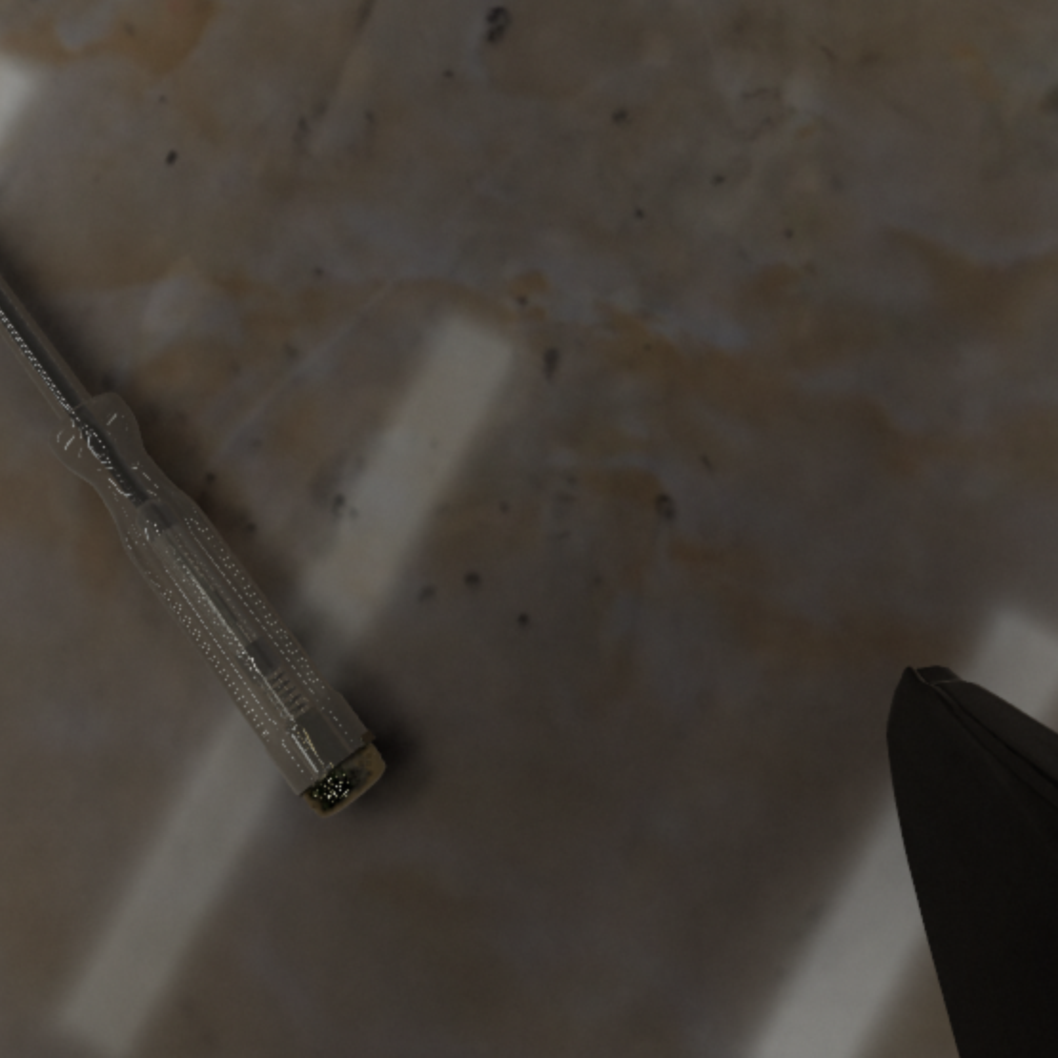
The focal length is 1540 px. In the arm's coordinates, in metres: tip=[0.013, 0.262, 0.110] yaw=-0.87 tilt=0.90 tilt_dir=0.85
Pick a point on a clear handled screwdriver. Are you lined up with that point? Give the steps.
Clear handled screwdriver: pixel (342, 746)
Where the gripper would land if lowered straight down: (549, 570)
Offset right in the image ≈ -0.030 m
Offset up in the image ≈ -0.025 m
Image right, in the arm's axes = (cos(yaw), sin(yaw)) = (cos(-0.87), sin(-0.87)) = (0.645, -0.764)
Image up, in the arm's axes = (-sin(yaw), cos(yaw)) = (0.764, 0.645)
Move = offset right × image right + offset up × image up = -0.030 × (0.645, -0.764) + (-0.025) × (0.764, 0.645) = (-0.038, 0.007) m
Target = tip + move = (0.013, 0.262) + (-0.038, 0.007) = (-0.025, 0.269) m
Length of the move = √((-0.038)² + 0.007²) = 0.039 m
Lined up (within 0.02 m)? 0.039 ≥ 0.02, so no
